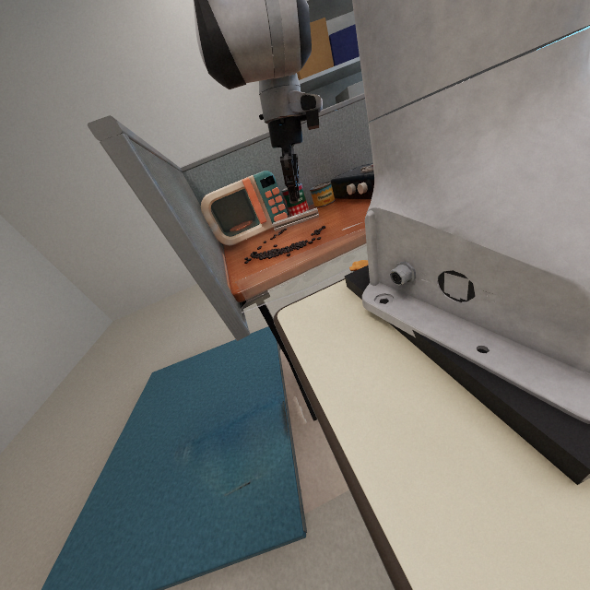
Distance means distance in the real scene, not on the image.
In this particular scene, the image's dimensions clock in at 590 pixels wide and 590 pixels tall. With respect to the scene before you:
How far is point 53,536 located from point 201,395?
0.69 metres

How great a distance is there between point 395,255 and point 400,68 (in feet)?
0.36

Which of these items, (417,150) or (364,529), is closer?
(417,150)

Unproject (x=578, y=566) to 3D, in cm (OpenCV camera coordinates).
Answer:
(10.2, 9.7, 7.6)

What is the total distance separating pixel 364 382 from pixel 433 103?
17.5 cm

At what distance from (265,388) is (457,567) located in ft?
3.36

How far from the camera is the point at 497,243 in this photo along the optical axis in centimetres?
10.6

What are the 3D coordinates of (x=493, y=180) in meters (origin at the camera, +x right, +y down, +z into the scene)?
(0.100, -0.058, 0.107)

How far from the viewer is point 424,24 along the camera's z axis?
100 millimetres

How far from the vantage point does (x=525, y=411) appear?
101mm

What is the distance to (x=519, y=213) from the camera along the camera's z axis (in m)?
0.10

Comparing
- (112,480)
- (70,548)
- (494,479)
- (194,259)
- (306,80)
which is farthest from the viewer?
(306,80)

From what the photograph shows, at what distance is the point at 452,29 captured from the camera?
0.10 m

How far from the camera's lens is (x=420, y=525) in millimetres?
96

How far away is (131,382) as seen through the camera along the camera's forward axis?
150.2 centimetres

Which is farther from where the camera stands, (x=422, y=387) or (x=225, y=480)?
(x=225, y=480)

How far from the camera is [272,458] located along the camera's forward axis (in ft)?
2.52

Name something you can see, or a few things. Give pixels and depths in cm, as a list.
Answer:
- grooved bar (305, 216): 58.8 cm
